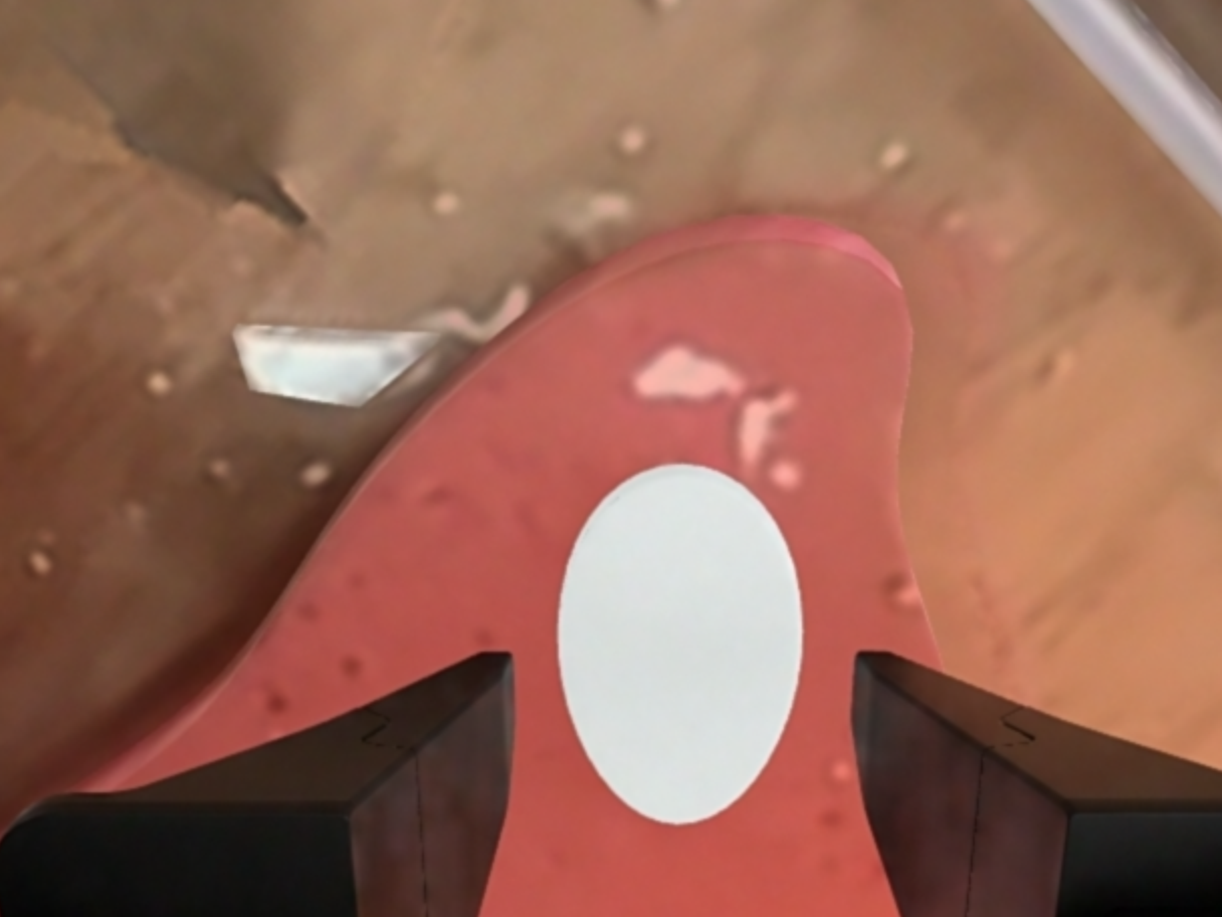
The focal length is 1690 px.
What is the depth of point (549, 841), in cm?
23.3
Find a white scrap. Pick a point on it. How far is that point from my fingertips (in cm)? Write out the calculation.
Where the fingertips would meet: at (683, 677), depth ≈ 20.7 cm
White scrap: at (268, 364), depth ≈ 21.4 cm
Forward = object depth − fingertip depth = 21.4 − 20.7 = 0.7 cm
Right of the fingertips ≈ -5.2 cm
Down from the fingertips ≈ -3.9 cm
Straight-line distance = √(forward² + right² + down²) = √(0.7² + (-5.2)² + (-3.9)²) = 6.5 cm
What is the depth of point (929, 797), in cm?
16.9
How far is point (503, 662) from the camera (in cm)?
19.5
